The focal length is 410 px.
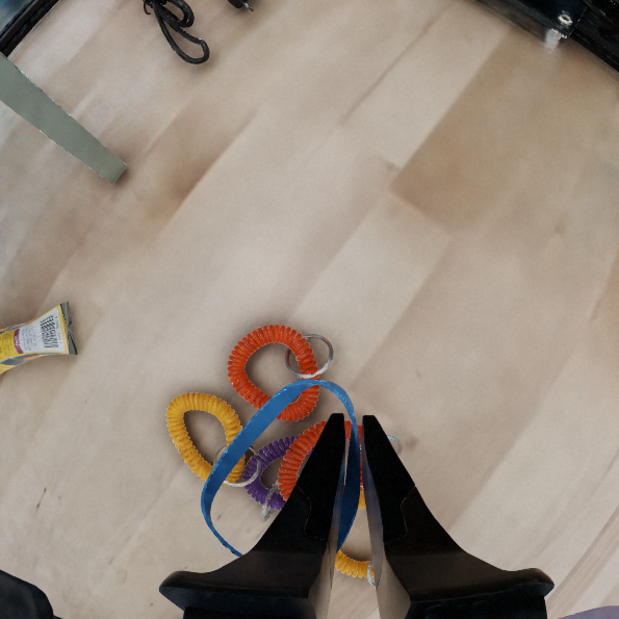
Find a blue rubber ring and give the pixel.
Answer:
(216,473)

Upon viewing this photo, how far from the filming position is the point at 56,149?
0.25 metres

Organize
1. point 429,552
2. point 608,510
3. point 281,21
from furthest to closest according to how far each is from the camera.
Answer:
point 281,21, point 608,510, point 429,552

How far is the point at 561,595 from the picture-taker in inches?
7.17

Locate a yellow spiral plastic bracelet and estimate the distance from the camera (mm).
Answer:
[172,414], 208 mm

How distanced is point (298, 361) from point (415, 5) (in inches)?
10.01

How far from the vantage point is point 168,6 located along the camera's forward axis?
0.25 metres

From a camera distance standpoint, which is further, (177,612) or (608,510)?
(177,612)

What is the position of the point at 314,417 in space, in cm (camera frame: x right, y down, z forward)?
(0.2, 5.7, 21.1)

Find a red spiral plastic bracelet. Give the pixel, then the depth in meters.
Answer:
(276,334), 0.206 meters

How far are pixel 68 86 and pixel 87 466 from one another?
0.28 m

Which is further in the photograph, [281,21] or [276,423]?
[281,21]

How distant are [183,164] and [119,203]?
0.160ft

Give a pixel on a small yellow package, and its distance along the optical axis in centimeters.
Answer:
[55, 337], 21.8 centimeters

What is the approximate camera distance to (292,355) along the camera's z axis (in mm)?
215

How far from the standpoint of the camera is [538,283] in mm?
203

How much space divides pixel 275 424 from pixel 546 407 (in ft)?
0.49

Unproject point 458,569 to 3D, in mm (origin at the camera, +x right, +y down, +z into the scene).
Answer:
(27, 51, 65)

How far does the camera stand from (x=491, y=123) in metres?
0.21

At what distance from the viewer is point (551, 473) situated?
19.2 cm

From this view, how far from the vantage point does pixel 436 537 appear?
0.08 metres
